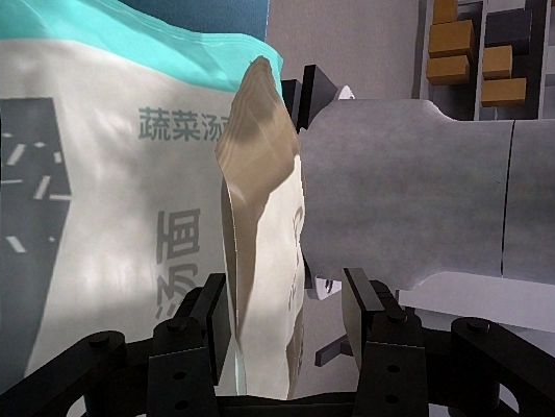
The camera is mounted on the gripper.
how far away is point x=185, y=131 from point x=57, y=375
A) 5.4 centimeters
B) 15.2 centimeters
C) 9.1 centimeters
C)
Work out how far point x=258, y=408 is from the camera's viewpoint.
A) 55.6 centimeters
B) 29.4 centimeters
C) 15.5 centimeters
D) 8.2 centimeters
D)
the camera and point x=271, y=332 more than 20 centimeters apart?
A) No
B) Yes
A)
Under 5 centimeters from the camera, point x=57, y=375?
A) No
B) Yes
A)
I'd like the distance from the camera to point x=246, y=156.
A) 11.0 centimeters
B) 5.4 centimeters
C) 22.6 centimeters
A)
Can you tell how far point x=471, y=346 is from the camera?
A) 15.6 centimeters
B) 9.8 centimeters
B)
